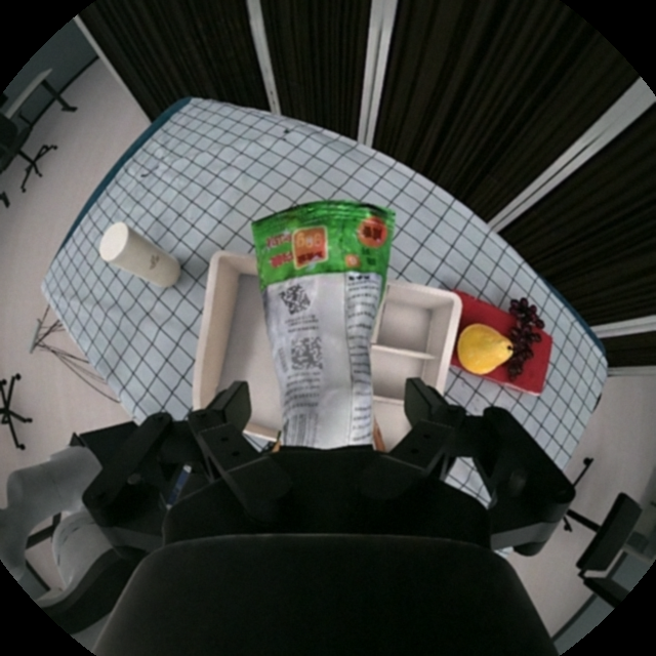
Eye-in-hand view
* **shallower of the snack bag near (345, 242) and the yellow pear near (480, 343):** snack bag
* **the yellow pear near (480, 343) to the snack bag near (345, 242) straight line (mm):** 260
* **depth to the cream-white cylinder near (138, 256) (mm):** 341
* **the surface at (417, 186) / the cream-white cylinder near (138, 256) distance (mm):** 519
